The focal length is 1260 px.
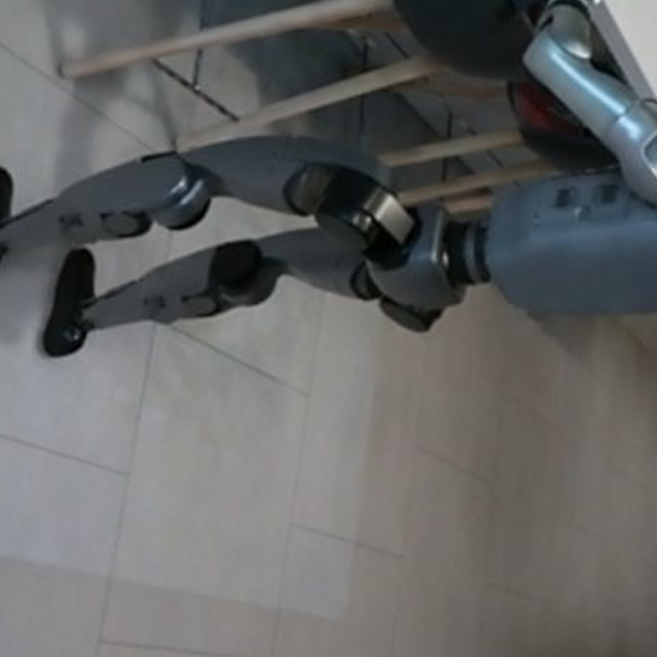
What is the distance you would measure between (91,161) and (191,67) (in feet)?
1.23

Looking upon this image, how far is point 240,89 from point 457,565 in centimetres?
164.6

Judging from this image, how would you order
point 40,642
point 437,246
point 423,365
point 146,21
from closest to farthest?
point 437,246 → point 40,642 → point 146,21 → point 423,365

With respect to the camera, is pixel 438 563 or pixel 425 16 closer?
pixel 425 16

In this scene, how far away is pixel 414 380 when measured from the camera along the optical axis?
339.6 centimetres

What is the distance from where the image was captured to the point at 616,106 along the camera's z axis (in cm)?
146.9

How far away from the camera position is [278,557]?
2.78m

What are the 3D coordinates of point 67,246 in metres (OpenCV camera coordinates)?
(-0.446, -0.140, 2.179)

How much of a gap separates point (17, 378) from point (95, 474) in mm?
260

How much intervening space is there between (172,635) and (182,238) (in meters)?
0.77

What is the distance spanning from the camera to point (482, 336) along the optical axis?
3823 millimetres

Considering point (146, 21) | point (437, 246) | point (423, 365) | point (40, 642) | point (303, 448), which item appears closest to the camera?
point (437, 246)

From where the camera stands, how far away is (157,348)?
7.872ft

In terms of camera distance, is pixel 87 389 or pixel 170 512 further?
pixel 170 512

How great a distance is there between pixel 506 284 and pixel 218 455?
1.07m

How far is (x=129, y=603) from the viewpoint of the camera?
7.609ft

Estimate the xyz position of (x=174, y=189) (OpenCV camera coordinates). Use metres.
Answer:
(-0.217, -0.196, 1.793)

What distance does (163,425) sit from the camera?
2.41 m

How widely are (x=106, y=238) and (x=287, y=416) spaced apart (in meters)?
1.02

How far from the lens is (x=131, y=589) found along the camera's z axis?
2.32 metres

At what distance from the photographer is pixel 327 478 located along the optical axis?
9.749 ft

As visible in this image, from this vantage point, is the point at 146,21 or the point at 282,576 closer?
the point at 146,21

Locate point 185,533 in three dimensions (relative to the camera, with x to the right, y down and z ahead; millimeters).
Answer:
(-278, 400, 2474)
